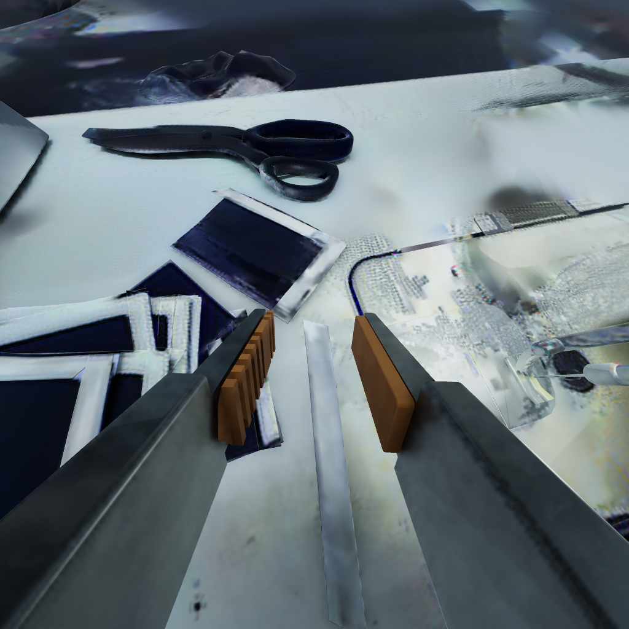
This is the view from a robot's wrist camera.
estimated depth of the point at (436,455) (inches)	1.1
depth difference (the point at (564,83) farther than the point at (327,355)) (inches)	5.0
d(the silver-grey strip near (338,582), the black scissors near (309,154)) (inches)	10.4
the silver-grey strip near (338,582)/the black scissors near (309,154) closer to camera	silver-grey strip
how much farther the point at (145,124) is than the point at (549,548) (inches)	7.0
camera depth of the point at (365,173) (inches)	6.9
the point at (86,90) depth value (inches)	9.4
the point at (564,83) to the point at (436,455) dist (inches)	18.8
